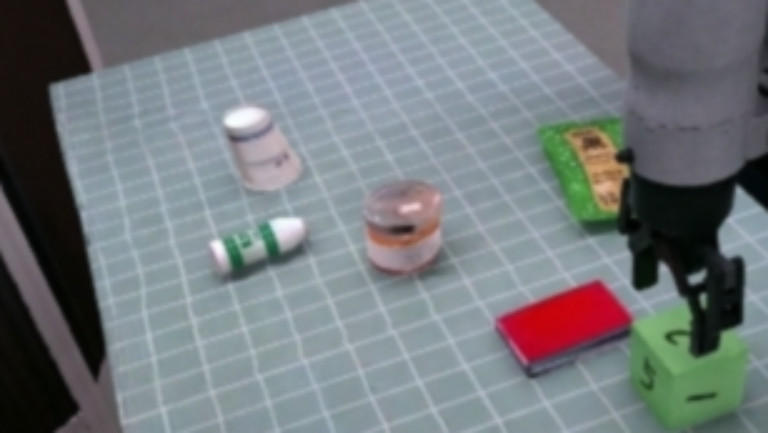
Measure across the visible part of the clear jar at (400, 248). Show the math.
Actual span ≈ 7.5 cm
Edge pixels: (368, 252), (439, 244)
Span in pixels = √((439 - 368)² + (252 - 244)²) = 71 px
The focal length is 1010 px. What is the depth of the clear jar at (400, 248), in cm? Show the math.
Depth = focal length × actual span / span in pixels = 1010 × 7.5 / 71 = 106.7 cm
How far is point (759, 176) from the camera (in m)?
1.362
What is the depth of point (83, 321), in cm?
177.1
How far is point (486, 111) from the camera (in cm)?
128.4
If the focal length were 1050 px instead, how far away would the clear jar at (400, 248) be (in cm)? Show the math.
Depth = focal length × actual span / span in pixels = 1050 × 7.5 / 71 = 110.9 cm
